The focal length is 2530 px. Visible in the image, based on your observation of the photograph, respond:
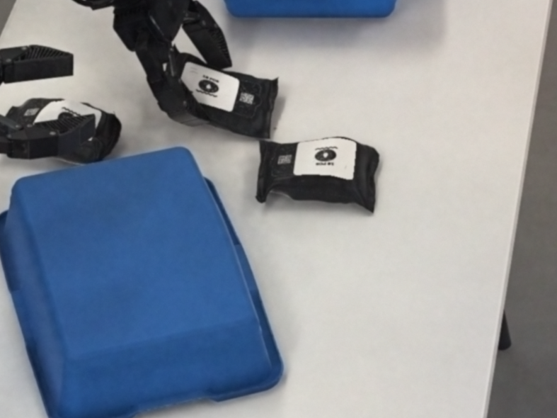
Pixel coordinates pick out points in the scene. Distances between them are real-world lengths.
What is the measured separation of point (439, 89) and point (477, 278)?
299mm

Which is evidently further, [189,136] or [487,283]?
[189,136]

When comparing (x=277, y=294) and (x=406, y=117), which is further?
(x=406, y=117)

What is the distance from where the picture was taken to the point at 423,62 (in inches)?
111.94

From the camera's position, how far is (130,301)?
2464 mm

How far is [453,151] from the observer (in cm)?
273.5

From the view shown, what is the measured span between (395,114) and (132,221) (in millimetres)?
379

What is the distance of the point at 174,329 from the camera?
7.994 ft

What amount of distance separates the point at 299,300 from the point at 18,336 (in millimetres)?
287

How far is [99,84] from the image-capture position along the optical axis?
282.4 cm

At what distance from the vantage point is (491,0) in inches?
115.06

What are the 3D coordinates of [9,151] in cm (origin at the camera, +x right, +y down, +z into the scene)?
(-25.7, -5.4, 241.3)

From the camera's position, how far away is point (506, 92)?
280.4 cm

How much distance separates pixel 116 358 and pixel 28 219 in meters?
0.21

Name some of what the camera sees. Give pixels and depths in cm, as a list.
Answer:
- black packet [322, 176]: 265.8 cm
- blue bin [79, 272]: 249.4 cm

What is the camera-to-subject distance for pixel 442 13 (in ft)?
9.53

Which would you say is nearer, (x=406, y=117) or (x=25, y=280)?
(x=25, y=280)

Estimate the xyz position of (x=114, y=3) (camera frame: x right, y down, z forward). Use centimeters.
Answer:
(-17.4, -21.7, 268.2)
